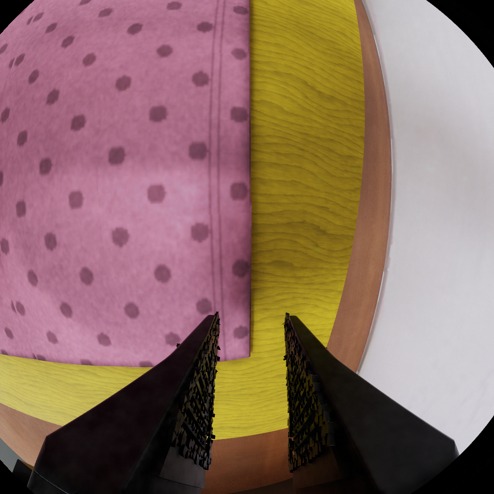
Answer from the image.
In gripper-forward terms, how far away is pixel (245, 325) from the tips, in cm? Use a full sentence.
Depth-wise, along the approach, pixel (245, 325) lies in front of the fingers by 1.2 centimetres.

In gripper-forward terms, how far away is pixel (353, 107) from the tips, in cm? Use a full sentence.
Depth-wise, along the approach, pixel (353, 107) lies in front of the fingers by 6.5 centimetres.

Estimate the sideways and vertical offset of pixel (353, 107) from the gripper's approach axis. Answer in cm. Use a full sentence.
To line the gripper up with pixel (353, 107) in its own frame, it should move 6.1 centimetres right and 9.8 centimetres up.

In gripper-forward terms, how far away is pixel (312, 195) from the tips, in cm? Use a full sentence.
Depth-wise, along the approach, pixel (312, 195) lies in front of the fingers by 4.2 centimetres.

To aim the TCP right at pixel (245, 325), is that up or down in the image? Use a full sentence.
To point straight at pixel (245, 325), the robot's hand shifts in its camera picture down.

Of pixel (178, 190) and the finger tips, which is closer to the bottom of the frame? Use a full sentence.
The finger tips are nearer the bottom of the frame than pixel (178, 190).

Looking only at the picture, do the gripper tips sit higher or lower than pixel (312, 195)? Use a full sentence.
In the picture, the gripper tips appear lower than pixel (312, 195).

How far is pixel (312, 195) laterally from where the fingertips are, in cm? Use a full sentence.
In the left-right direction, pixel (312, 195) is displaced from the claw by 3.1 centimetres right.

